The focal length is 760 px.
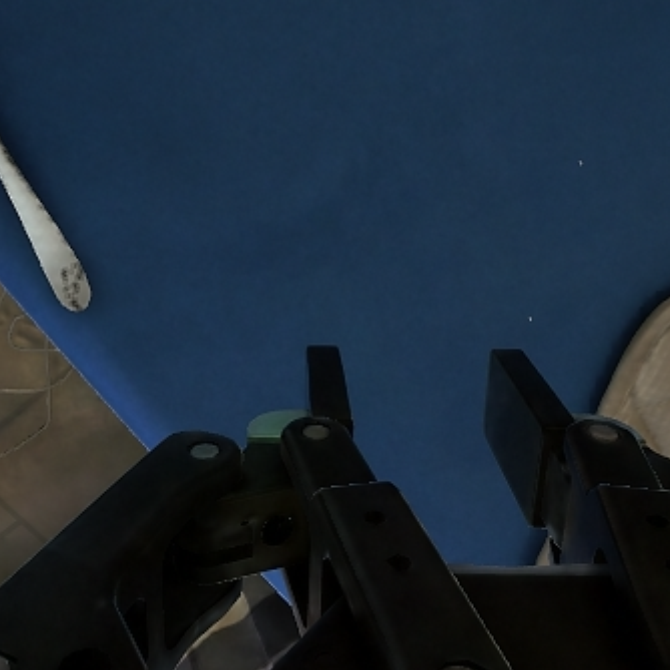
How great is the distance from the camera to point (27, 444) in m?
1.283

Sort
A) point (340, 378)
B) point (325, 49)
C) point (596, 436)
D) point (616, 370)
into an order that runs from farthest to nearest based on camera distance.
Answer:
1. point (616, 370)
2. point (325, 49)
3. point (340, 378)
4. point (596, 436)

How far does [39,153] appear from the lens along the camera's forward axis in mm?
257

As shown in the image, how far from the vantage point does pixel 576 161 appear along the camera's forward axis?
296mm

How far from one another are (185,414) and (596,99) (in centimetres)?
20.2

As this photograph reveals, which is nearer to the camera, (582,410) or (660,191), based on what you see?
(660,191)

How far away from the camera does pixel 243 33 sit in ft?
0.835

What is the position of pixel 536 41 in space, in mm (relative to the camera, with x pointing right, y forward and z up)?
(74, 275, 108)

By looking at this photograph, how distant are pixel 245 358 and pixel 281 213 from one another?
0.060m

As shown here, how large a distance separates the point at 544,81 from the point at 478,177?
4.3cm

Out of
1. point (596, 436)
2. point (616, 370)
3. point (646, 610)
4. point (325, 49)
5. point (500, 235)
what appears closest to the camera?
point (646, 610)

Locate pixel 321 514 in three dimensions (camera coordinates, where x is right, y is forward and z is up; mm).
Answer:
(-2, 102, -23)

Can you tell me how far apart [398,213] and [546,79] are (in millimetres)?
74

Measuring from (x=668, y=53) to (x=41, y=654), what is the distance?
29.5 cm

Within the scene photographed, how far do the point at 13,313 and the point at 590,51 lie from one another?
3.610ft

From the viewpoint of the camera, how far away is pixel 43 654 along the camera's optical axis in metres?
0.081

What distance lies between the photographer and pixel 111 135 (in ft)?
0.850

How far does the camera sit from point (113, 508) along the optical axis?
10.5 centimetres

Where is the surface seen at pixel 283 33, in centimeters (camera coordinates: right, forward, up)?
(-1.8, 25.7, 10.6)

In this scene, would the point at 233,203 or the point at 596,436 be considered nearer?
the point at 596,436

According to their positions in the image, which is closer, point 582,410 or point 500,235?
point 500,235

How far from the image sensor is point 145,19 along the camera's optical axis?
24.7cm

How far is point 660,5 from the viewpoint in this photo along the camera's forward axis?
27.9cm
